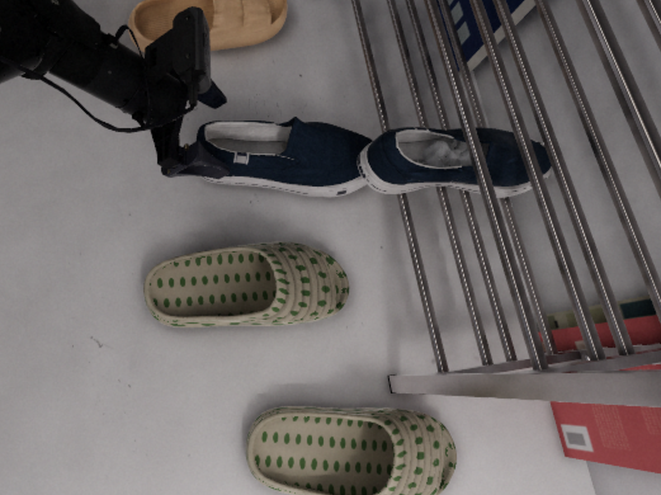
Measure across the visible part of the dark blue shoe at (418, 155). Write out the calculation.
Actual span ~ 7.7 cm
Opposite edges: (418, 127), (418, 188)
Span in the image = 188 - 127 = 61 px
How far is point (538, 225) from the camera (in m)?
0.645
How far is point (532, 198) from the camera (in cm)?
65.5
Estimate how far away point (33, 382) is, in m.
0.476
